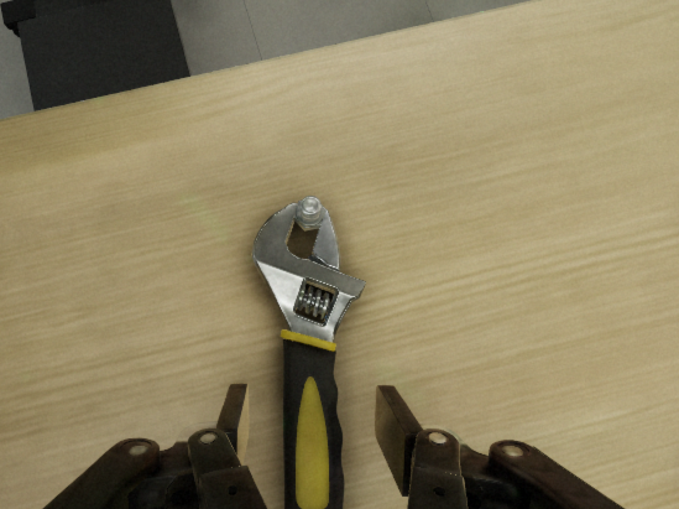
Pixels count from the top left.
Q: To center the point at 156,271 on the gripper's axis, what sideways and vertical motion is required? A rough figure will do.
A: 3 in to the left; 2 in up
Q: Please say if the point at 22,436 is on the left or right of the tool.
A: left
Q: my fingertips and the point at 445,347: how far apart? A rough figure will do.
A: roughly 3 in
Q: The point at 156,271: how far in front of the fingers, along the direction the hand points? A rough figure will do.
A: roughly 2 in
